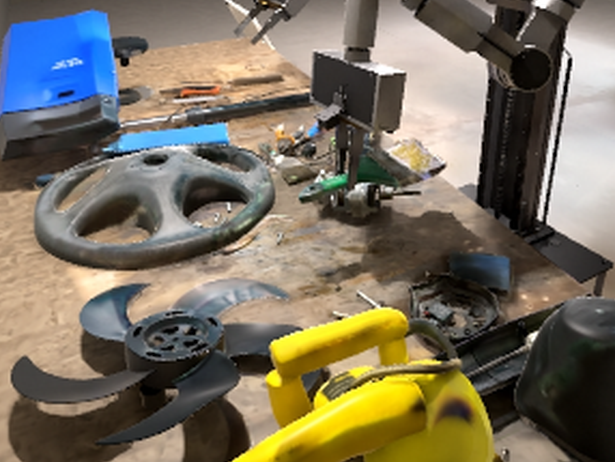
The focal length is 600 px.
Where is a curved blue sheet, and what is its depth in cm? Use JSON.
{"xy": [497, 267], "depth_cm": 86.7}
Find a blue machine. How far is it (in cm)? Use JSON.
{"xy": [56, 110], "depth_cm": 115.6}
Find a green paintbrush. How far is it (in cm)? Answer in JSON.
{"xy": [409, 166], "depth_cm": 91.2}
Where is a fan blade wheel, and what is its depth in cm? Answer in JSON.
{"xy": [203, 323], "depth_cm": 74.2}
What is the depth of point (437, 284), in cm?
84.3
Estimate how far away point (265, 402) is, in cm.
68.3
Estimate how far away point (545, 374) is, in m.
0.611
